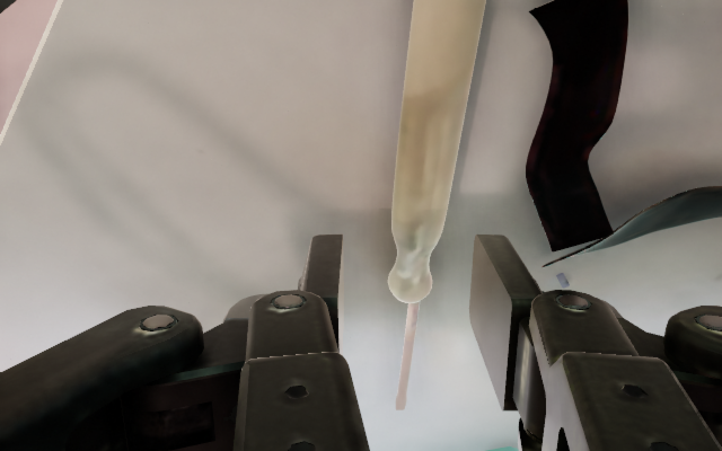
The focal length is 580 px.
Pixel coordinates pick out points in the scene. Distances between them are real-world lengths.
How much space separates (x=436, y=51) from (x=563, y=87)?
0.03 meters

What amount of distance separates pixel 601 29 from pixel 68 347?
0.10m

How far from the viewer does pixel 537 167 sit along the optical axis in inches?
5.06

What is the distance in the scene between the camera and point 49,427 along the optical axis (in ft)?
0.21

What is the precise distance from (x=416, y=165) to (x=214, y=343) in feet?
0.17

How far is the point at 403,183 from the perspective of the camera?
0.400 feet

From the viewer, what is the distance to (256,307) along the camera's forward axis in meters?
0.09

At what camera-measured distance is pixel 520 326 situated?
0.10 metres

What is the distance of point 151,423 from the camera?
80 mm

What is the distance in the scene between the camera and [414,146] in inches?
4.51

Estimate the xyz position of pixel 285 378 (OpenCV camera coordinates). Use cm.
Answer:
(-0.8, 1.6, 6.0)

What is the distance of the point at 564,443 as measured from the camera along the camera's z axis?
6.4cm

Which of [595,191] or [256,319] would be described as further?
[595,191]

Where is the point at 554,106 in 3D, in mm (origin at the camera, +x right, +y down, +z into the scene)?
(40, -24, 120)

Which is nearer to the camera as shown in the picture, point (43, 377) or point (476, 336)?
point (43, 377)

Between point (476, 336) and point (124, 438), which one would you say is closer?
point (124, 438)

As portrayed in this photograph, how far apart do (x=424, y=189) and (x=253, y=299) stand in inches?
1.65
